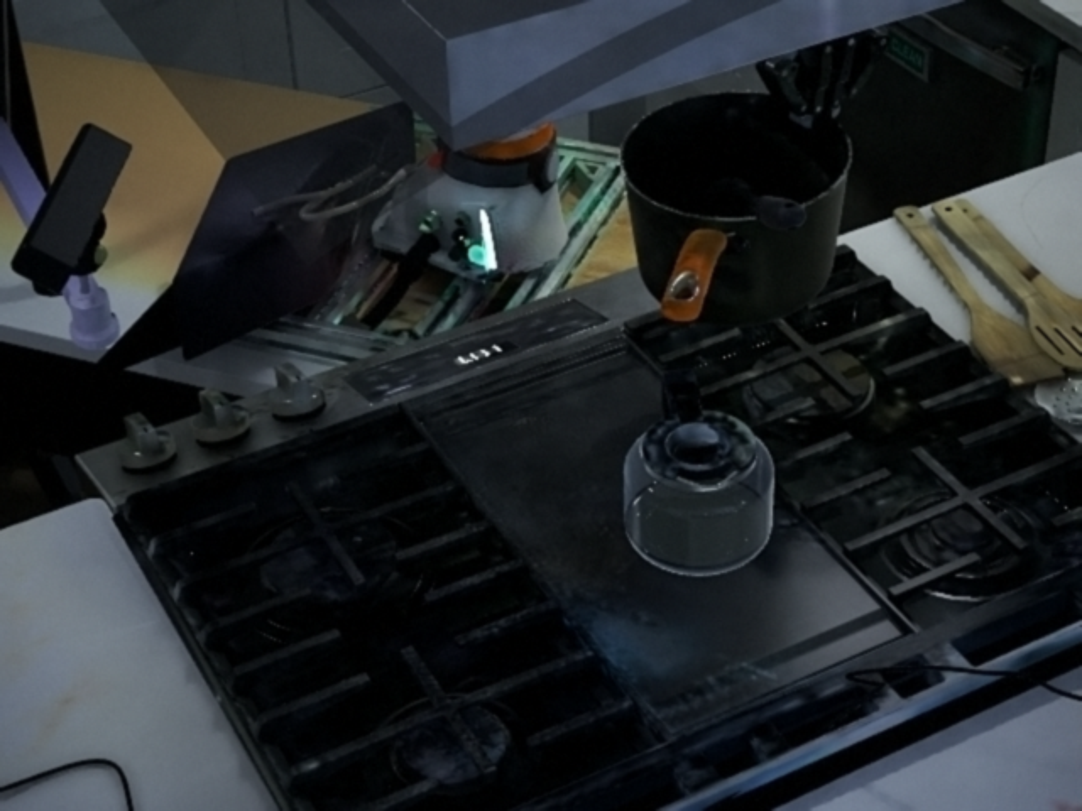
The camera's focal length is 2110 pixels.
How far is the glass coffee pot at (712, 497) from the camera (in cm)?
176.2
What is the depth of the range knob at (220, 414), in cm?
193.8
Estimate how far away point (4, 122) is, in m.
1.91
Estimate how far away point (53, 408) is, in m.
2.56
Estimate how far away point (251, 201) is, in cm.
230.4
